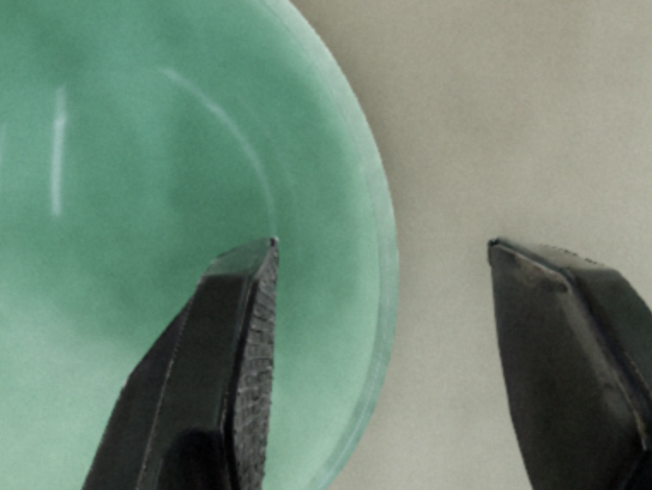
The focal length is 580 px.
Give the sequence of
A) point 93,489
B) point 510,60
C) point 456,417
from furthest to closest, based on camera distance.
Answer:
point 456,417, point 510,60, point 93,489

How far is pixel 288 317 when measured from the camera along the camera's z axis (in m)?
0.151

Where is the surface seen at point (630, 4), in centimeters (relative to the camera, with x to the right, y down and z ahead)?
(6.8, -5.4, 12.9)

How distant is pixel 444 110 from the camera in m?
0.143

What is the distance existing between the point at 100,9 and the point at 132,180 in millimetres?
48

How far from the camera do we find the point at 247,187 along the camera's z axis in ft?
0.502

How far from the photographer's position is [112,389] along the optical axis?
6.36 inches

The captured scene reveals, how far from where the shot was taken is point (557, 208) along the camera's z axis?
0.464ft

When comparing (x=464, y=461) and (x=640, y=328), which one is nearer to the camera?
(x=640, y=328)

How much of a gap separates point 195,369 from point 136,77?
10.9 centimetres

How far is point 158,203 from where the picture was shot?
0.529 ft

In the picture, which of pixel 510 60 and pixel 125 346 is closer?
pixel 510 60

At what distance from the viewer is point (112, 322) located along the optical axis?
0.167 meters

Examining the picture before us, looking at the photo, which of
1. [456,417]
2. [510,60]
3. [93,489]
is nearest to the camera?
[93,489]

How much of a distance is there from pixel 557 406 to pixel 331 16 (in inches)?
4.24

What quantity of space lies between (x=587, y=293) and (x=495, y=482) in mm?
104

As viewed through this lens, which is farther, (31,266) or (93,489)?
(31,266)

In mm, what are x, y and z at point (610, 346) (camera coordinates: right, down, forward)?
(32, 11, 67)

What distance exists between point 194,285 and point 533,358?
103mm

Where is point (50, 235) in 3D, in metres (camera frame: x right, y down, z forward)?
(-0.080, -0.003, 0.165)

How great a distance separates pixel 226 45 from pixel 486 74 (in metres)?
0.063

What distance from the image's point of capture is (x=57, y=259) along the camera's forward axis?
0.166 meters

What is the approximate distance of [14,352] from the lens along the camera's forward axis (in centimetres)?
15.8
